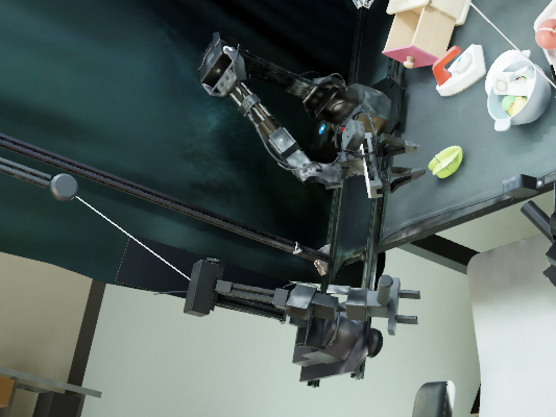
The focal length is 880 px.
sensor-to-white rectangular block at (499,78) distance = 5.3 ft
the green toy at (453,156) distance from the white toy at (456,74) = 0.6 ft
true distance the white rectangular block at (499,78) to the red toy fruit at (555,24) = 0.4 ft
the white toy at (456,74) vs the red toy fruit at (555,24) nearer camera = The red toy fruit
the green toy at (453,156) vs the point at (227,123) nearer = The green toy at (453,156)
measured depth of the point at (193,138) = 6.4 ft
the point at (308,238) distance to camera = 6.7 ft
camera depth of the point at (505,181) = 5.1 ft
